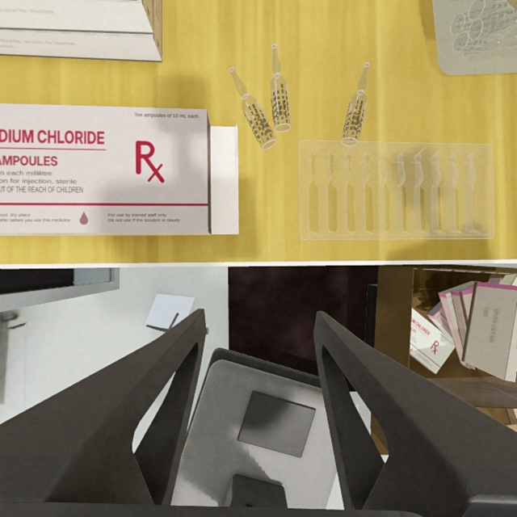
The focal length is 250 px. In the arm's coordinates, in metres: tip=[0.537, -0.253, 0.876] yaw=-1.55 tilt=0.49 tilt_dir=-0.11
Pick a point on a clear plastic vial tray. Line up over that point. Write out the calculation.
Clear plastic vial tray: at (448, 190)
Spot straight below the gripper: (243, 268)
Offset right in the picture ≈ 0.196 m
Offset up in the picture ≈ 0.104 m
Picture right, in the arm's axes = (cos(yaw), sin(yaw)) = (cos(-1.55), sin(-1.55)) = (0.021, -1.000)
Picture up, in the arm's axes = (-sin(yaw), cos(yaw)) = (1.000, 0.021)
Move = offset right * picture right + offset up * picture up = 0.196 * (0.021, -1.000) + 0.104 * (1.000, 0.021) = (0.108, -0.194) m
Target = tip + move = (0.537, -0.253) + (0.108, -0.194) = (0.645, -0.447) m
Distance to move = sqrt(0.108^2 + (-0.194)^2) = 0.222 m
Lined up to begin with (within 0.02 m)? 0.222 >= 0.02, so no
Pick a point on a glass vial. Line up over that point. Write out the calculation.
Glass vial: at (352, 124)
Spot straight below the gripper: (243, 268)
Offset right in the picture ≈ 0.094 m
Offset up in the picture ≈ 0.161 m
Picture right, in the arm's axes = (cos(yaw), sin(yaw)) = (cos(-1.55), sin(-1.55)) = (0.021, -1.000)
Picture up, in the arm's axes = (-sin(yaw), cos(yaw)) = (1.000, 0.021)
Move = offset right * picture right + offset up * picture up = 0.094 * (0.021, -1.000) + 0.161 * (1.000, 0.021) = (0.163, -0.091) m
Target = tip + move = (0.537, -0.253) + (0.163, -0.091) = (0.700, -0.344) m
Distance to move = sqrt(0.163^2 + (-0.091)^2) = 0.187 m
Lined up to begin with (within 0.02 m)? 0.187 >= 0.02, so no
